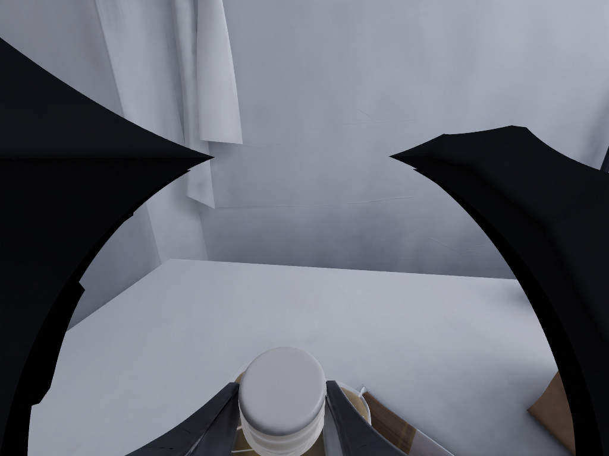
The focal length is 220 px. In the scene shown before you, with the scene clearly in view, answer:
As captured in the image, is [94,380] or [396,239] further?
[396,239]

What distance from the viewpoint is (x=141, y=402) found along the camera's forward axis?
0.938 feet

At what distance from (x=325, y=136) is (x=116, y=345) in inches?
28.27

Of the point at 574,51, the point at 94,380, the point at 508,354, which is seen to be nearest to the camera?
the point at 94,380

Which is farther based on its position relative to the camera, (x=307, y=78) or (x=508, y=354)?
(x=307, y=78)

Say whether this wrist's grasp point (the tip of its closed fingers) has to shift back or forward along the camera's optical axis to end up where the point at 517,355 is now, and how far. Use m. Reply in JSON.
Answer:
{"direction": "forward", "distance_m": 0.240}

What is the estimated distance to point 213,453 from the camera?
0.08 meters

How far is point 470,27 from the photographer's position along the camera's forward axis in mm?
606

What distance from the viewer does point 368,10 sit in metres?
0.61

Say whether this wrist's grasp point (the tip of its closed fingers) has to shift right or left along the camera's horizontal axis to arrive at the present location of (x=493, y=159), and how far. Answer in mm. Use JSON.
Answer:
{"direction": "right", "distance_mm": 22}

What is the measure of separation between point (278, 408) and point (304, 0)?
86.4 cm

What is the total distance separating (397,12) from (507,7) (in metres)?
0.28

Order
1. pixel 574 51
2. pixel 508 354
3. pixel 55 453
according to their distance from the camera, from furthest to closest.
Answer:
1. pixel 574 51
2. pixel 508 354
3. pixel 55 453

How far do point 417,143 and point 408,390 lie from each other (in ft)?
2.24

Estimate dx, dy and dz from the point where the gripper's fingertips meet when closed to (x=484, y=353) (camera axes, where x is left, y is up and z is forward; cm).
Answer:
(-29.7, -11.3, 24.4)

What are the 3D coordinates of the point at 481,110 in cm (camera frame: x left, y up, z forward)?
(-53.2, 35.5, 67.0)

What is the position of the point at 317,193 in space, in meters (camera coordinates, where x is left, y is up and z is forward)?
(-0.048, 0.124, 0.792)

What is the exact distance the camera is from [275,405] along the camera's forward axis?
92 mm

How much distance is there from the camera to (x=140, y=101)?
63.7cm

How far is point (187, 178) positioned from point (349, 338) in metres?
0.66

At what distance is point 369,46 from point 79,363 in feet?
3.10

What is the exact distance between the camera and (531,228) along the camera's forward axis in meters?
0.01

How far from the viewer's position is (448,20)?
606mm

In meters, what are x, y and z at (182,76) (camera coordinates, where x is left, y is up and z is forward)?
(0.358, 0.445, 0.651)

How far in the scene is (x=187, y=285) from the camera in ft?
1.72

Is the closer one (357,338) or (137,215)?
(357,338)

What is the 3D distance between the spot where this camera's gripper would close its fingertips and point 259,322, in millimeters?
325
